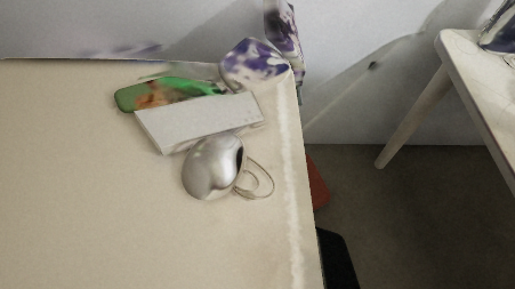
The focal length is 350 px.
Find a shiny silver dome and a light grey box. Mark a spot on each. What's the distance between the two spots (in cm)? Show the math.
Shiny silver dome: at (201, 178), depth ≈ 62.4 cm
Light grey box: at (243, 110), depth ≈ 73.2 cm
Offset in the image plane ≈ 13.8 cm
Depth offset = 73.2 − 62.4 = 10.8 cm
Total distance = √(offset in the image plane² + depth offset²) = √(13.8² + 10.8²) = 17.5 cm
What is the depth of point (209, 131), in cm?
68.8
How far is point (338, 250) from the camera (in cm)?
117.9
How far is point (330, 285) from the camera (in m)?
1.112
